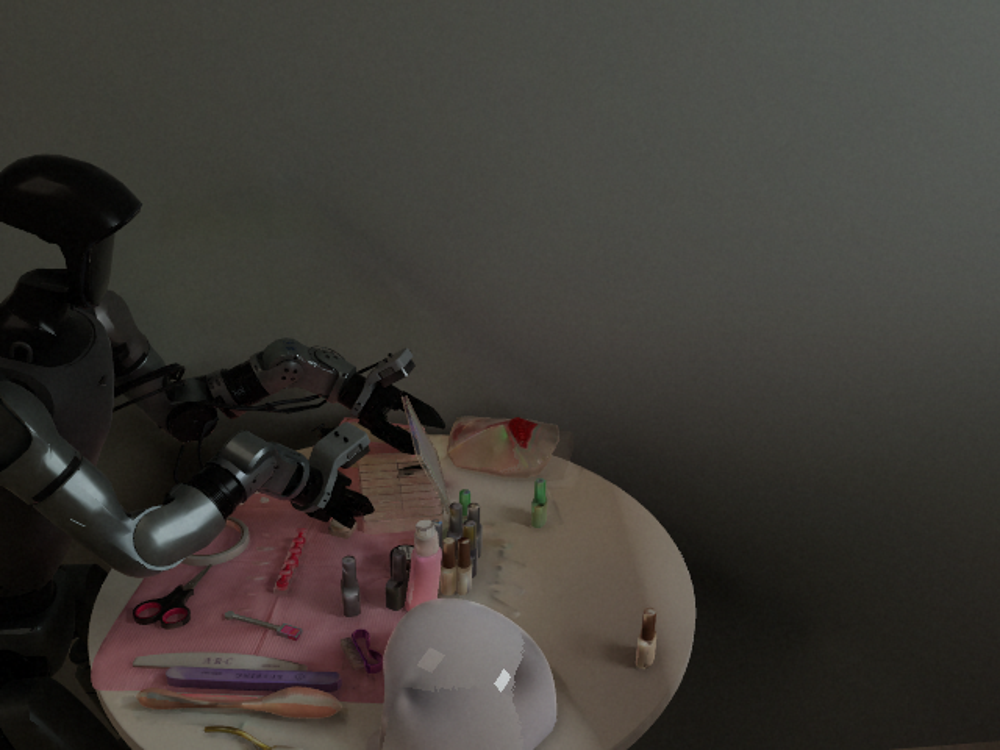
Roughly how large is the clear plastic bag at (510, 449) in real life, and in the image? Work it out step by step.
Actual span ≈ 18.5 cm
Edges: (447, 447), (573, 451)
Span in pixels = √((573 - 447)² + (451 - 447)²) = 126 px
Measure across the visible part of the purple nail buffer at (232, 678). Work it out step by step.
Actual span ≈ 18.4 cm
Edges: (165, 676), (341, 683)
Span in pixels = √((341 - 165)² + (683 - 676)²) = 176 px
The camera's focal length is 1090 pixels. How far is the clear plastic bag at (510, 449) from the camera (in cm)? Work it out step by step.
Depth = focal length × actual span / span in pixels = 1090 × 18.5 / 126 = 160.0 cm
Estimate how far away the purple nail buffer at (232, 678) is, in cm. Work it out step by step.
Depth = focal length × actual span / span in pixels = 1090 × 18.4 / 176 = 114.0 cm
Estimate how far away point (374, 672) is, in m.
1.19
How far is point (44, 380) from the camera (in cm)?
110.6
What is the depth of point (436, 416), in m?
1.55
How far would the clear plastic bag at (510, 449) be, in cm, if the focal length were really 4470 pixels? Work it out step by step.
Depth = focal length × actual span / span in pixels = 4470 × 18.5 / 126 = 656.3 cm
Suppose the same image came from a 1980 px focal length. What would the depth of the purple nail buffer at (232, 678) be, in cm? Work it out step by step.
Depth = focal length × actual span / span in pixels = 1980 × 18.4 / 176 = 207.0 cm
